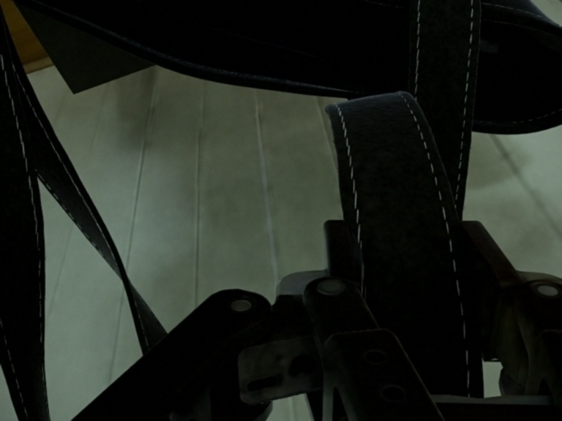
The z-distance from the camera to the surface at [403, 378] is 89 mm.
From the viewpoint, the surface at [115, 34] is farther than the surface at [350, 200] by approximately 133 mm.
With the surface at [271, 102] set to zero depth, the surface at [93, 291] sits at -181 mm.
